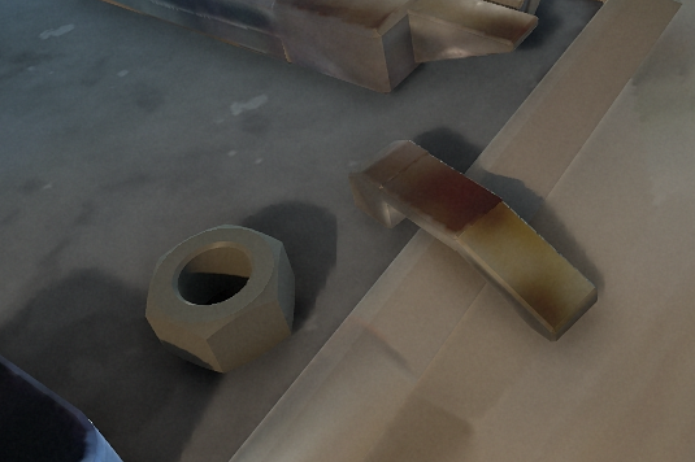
What's the range from the camera to the large hex nut in centimeters? No need to be exact. The distance from the camera to the large hex nut is 13 cm.
